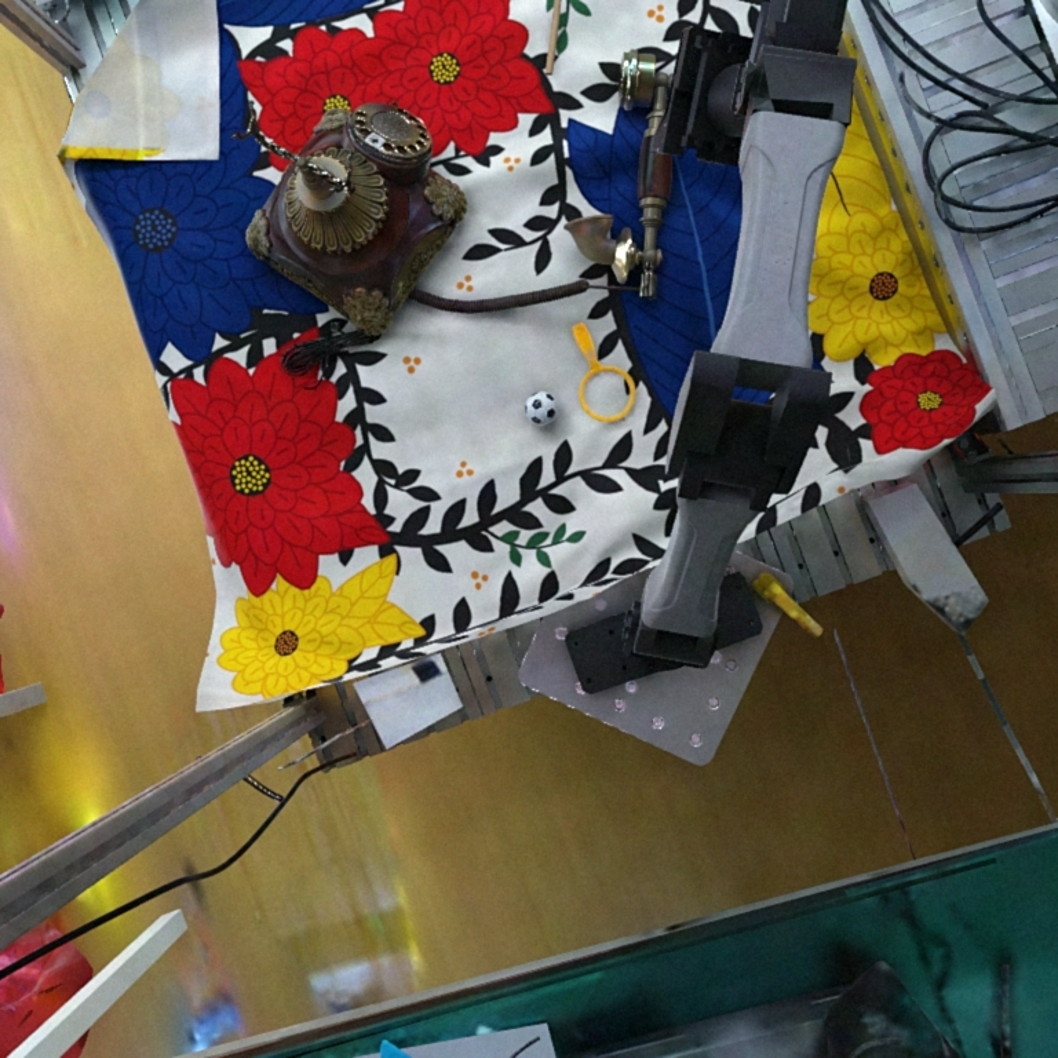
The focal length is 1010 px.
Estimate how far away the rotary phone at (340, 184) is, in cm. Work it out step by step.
Actual span ≈ 21.2 cm
Endpoints: (278, 270), (398, 106)
Apparent span = √((398 - 278)² + (270 - 106)²) = 203 px
Distance = focal length · actual span / apparent span = 1010 · 21.2 / 203 = 105.5 cm
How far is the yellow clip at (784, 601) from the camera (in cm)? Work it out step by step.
Actual span ≈ 8.6 cm
Endpoints: (757, 577), (820, 634)
Apparent span = √((820 - 757)² + (634 - 577)²) = 85 px
Distance = focal length · actual span / apparent span = 1010 · 8.6 / 85 = 102.2 cm
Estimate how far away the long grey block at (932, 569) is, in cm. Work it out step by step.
Actual span ≈ 17.0 cm
Endpoints: (883, 490), (969, 627)
Apparent span = √((969 - 883)² + (627 - 490)²) = 162 px
Distance = focal length · actual span / apparent span = 1010 · 17.0 / 162 = 106.0 cm
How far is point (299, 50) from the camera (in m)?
1.11
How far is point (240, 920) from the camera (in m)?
1.91
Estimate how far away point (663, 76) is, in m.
1.05
